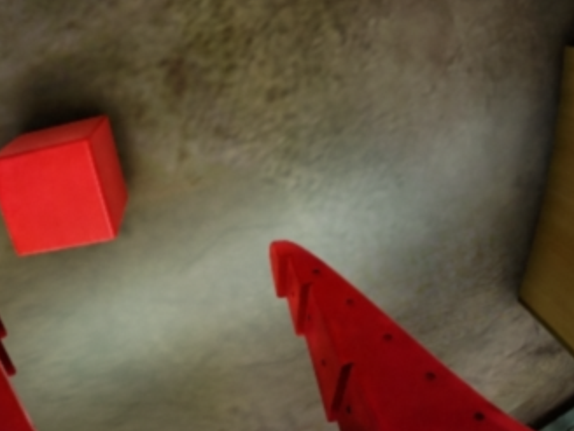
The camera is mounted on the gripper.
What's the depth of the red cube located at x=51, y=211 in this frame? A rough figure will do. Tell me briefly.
14 centimeters, roughly.
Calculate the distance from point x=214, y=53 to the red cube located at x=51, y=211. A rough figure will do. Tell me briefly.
Roughly 8 centimeters.
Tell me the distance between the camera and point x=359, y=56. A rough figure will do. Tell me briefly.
Close to 18 centimeters.
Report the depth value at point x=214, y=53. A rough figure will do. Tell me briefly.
Depth: 17 centimeters.
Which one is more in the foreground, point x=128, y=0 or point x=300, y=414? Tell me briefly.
Should be point x=128, y=0.
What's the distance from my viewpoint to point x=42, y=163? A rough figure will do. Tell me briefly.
14 centimeters.
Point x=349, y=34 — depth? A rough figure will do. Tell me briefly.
Around 18 centimeters.
